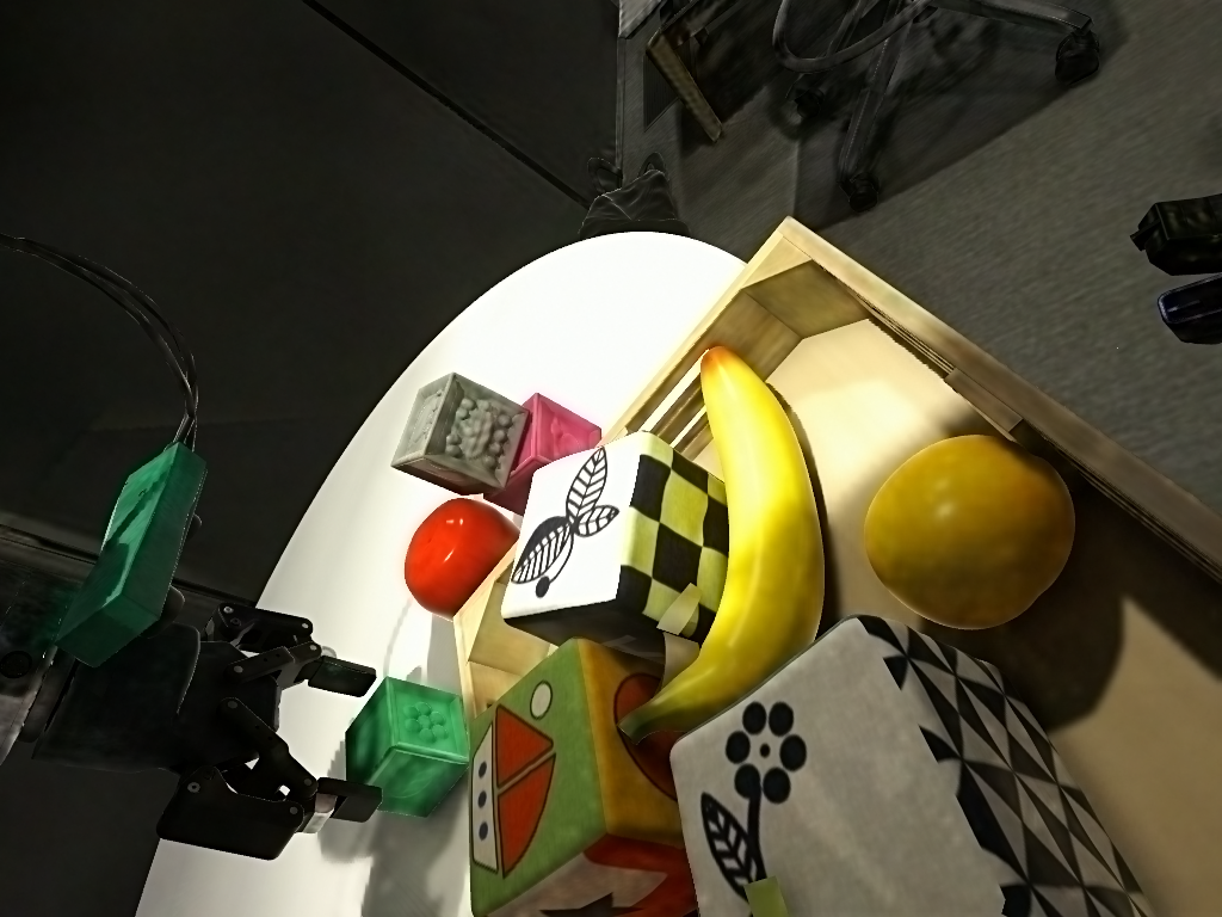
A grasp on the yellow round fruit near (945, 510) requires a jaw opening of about 59 millimetres.
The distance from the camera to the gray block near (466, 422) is 428 millimetres.
